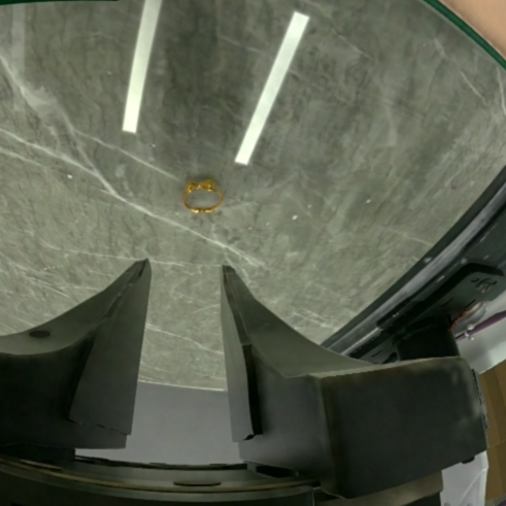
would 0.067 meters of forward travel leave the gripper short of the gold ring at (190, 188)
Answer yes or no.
No
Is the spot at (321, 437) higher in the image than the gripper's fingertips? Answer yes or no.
No
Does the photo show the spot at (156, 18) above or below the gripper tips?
Above
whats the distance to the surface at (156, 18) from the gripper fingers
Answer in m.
0.097
